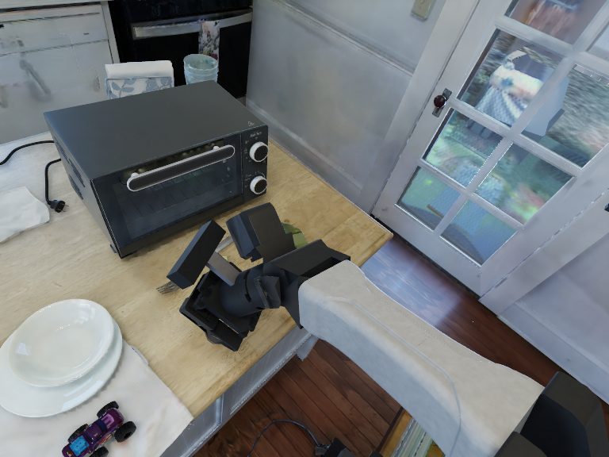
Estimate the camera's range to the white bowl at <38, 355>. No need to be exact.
approx. 0.53m

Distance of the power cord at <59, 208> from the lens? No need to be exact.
approx. 0.72m

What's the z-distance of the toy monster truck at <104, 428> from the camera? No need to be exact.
approx. 0.46m

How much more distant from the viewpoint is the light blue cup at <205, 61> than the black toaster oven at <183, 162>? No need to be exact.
approx. 0.39m

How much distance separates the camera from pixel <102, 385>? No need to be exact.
approx. 0.52m

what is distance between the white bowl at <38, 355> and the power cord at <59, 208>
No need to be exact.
approx. 0.32m

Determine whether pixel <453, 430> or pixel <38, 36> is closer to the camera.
pixel <453, 430>

